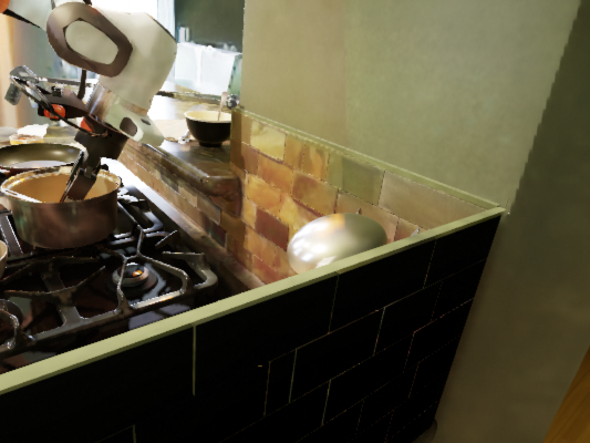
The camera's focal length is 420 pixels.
What is the distance between the camera and the spot at pixel (285, 326)? Roughly is fine. -> 10 in
What is the distance between the camera and the spot at pixel (465, 83)? Roughly is fine. -> 17 in
What is the distance between the camera and the spot at pixel (467, 399)? Roughly is fine. -> 20 in
What is the distance between the camera and the spot at pixel (414, 48)? Roughly is fine. -> 19 in
What is the distance between the camera and the spot at pixel (550, 297)? Roughly is fine. -> 16 in
What is the distance between the camera and the spot at pixel (401, 306)? Roughly is fine. -> 14 in
I want to know how far the spot at pixel (32, 193) is from the camera. Roughly is fine. -> 31 in
